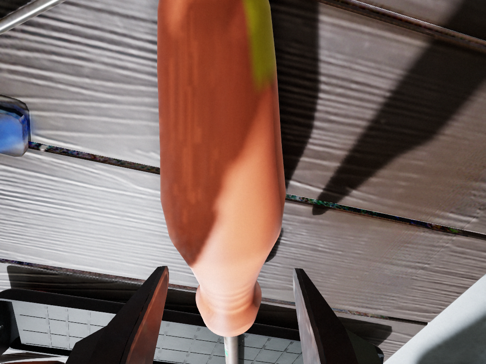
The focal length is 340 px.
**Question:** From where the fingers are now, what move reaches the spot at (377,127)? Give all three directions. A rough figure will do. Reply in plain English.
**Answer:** 2 inches to the right, 2 inches up and 0 inches forward to reach the spot at (377,127).

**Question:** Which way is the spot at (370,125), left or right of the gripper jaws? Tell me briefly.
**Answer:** right

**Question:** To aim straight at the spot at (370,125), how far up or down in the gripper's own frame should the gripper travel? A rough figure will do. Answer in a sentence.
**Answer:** Moving 2 inches up aligns it.

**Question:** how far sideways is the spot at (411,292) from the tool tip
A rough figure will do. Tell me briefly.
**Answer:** Looks like 3 inches to the right.

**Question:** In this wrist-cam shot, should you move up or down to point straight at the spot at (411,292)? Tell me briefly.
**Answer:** Direction: down.

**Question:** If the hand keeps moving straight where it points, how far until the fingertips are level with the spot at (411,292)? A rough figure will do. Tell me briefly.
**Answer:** 1 inch.

